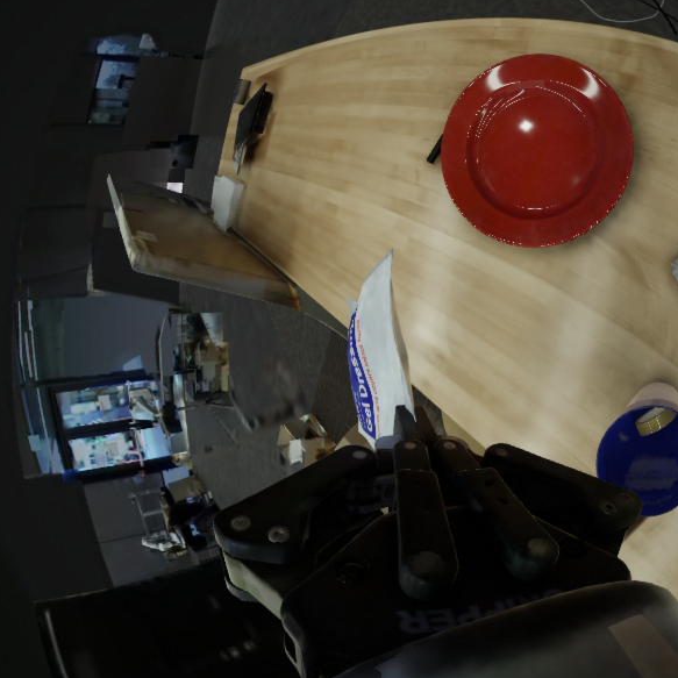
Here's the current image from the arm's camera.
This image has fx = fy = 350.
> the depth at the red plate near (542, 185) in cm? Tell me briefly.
About 34.5 cm from the camera.
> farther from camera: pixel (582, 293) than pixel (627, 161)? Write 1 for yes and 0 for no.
1
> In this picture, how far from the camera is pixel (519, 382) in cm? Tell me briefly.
About 40.3 cm from the camera.
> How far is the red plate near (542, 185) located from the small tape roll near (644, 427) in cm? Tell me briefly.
About 29.1 cm, straight-line.
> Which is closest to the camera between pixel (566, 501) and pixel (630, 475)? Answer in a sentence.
It's pixel (566, 501).
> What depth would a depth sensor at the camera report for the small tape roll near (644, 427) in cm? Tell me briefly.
About 24.2 cm.
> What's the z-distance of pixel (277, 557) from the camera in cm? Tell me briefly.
Depth: 6.9 cm.
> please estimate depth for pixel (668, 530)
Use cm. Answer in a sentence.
It's about 23.3 cm away.
